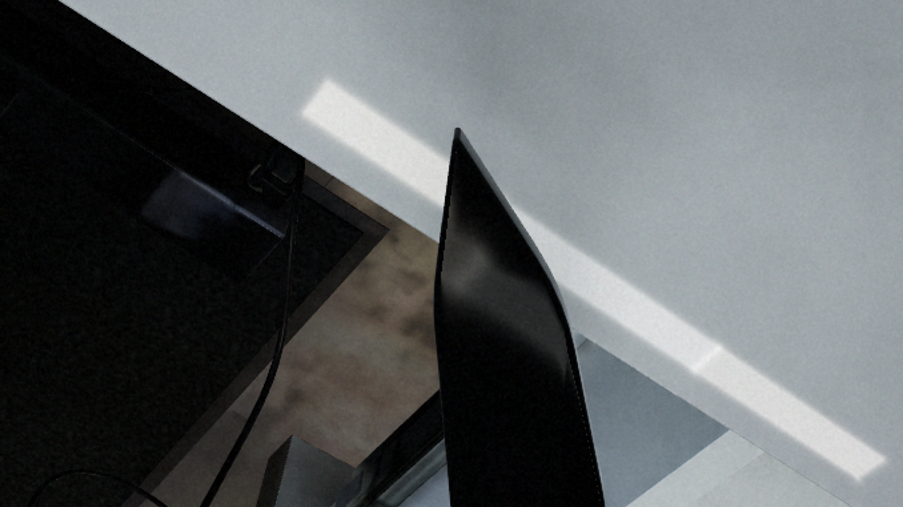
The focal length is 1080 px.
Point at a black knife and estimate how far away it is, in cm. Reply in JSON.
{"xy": [490, 317], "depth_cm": 8.6}
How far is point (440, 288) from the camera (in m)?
0.08
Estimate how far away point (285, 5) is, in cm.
13.0
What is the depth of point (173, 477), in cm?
146.0
